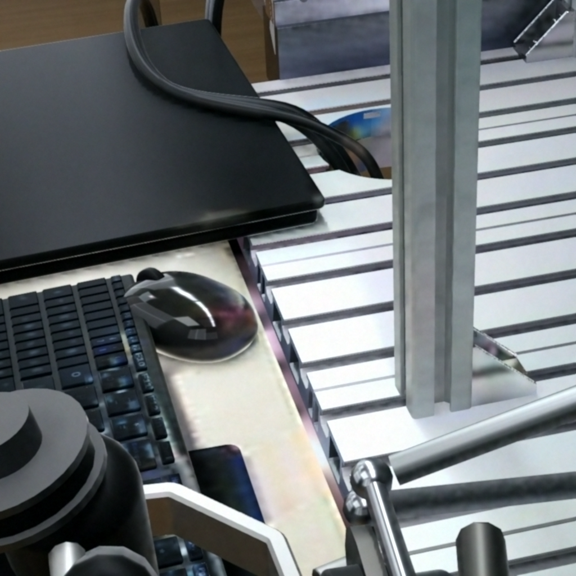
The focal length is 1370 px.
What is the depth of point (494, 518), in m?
0.590
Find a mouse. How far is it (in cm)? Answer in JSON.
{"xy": [181, 298], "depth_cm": 69.2}
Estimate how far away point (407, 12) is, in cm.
53.5
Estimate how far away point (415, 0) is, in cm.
52.8
